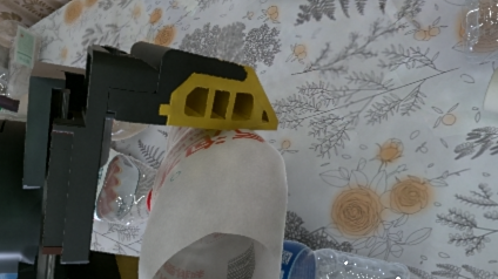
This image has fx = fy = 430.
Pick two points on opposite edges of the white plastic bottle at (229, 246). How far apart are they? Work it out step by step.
True size ≈ 4.4 cm
Edges: (142, 243), (283, 249)
Size in the image = √((283 - 142)² + (249 - 243)²) = 141 px
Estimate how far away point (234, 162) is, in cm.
13.9
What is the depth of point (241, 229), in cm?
11.7
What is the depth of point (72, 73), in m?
0.146
